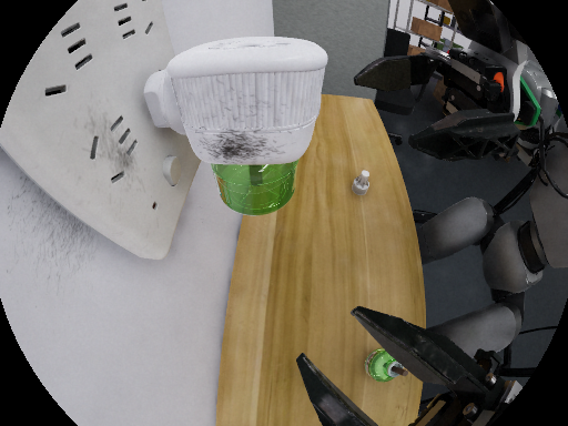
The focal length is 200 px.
1. The white mosquito repellent heater @ 239,84 or pixel 322,215: which one is farther away from the camera?
pixel 322,215
2. Please give distance of the white mosquito repellent heater @ 239,84 from pixel 326,166. I need it in centimeters. Just the number.
34.0
3. What's the range from the camera to pixel 266,149 (centimeters)? Just the number.
6.6
4. How far does the camera sit from pixel 310,160 (centimeters)? Just the number.
38.1
5. what is distance of pixel 367,114 to the camera
I need it in centimeters. Just the number.
45.8
6. Find the distance between pixel 438,170 and the camera. I need it in centimeters. Just the number.
121.0
7. Could you estimate how far pixel 326,166 is from the camera (centimeters)? Just the number.
37.0
